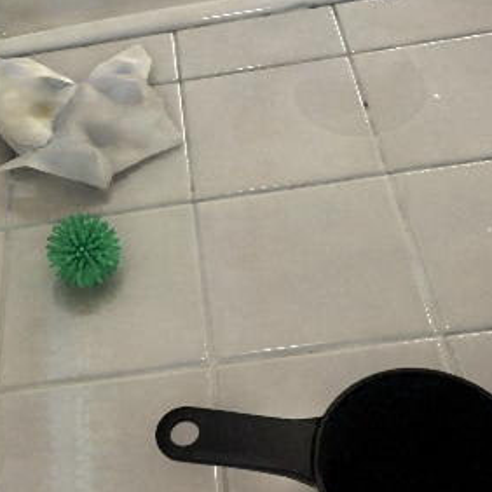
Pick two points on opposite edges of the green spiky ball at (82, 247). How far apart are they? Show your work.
Real size: about 3.9 cm
Opposite edges: (82, 213), (82, 287)
Apparent size = 287 - 213 = 74 px
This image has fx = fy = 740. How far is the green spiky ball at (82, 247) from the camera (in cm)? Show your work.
Distance = focal length * real size / apparent size = 740 * 3.9 / 74 = 39.0 cm
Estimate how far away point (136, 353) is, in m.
0.376
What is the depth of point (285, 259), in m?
0.396
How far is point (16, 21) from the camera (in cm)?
89.3
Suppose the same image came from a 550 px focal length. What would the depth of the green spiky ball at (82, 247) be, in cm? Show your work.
Distance = focal length * real size / apparent size = 550 * 3.9 / 74 = 29.0 cm
